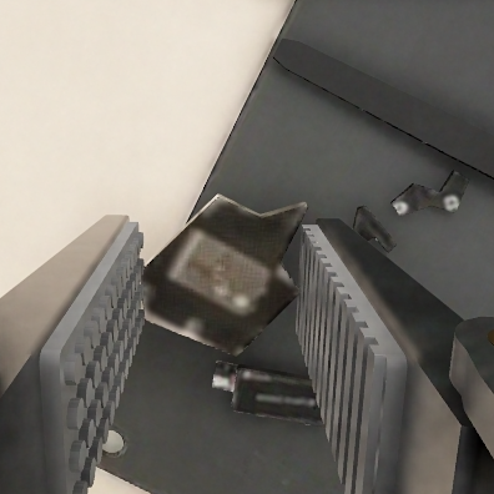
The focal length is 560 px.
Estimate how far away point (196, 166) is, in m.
0.147
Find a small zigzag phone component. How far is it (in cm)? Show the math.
Location: (409, 203)
Endpoints: (396, 210), (466, 187)
Size in pixels = √((466 − 396)² + (210 − 187)²) = 74 px
Actual size ≈ 1.8 cm
Distance from the camera = focal length × actual size ÷ size in pixels = 560 × 1.8 ÷ 74 = 13.6 cm
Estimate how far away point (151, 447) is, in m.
0.158
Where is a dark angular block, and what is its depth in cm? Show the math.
Location: (208, 290)
Endpoints: (144, 266), (295, 282)
Size in pixels = √((295 − 144)² + (282 − 266)²) = 152 px
Actual size ≈ 2.9 cm
Distance from the camera = focal length × actual size ÷ size in pixels = 560 × 2.9 ÷ 152 = 10.7 cm
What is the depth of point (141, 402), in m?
0.156
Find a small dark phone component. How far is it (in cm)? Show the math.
Location: (363, 223)
Endpoints: (355, 212), (388, 253)
Size in pixels = √((388 − 355)² + (253 − 212)²) = 53 px
Actual size ≈ 1.4 cm
Distance from the camera = focal length × actual size ÷ size in pixels = 560 × 1.4 ÷ 53 = 14.8 cm
